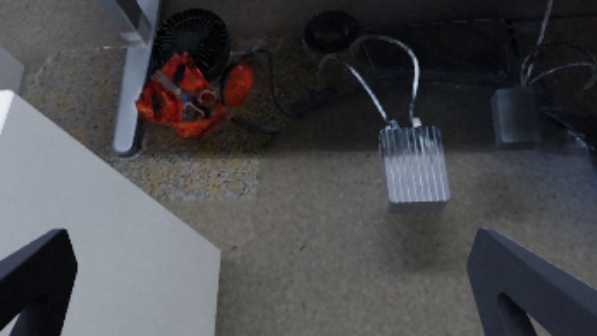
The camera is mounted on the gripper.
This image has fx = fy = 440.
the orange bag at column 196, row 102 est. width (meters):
0.17
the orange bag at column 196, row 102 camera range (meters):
1.09
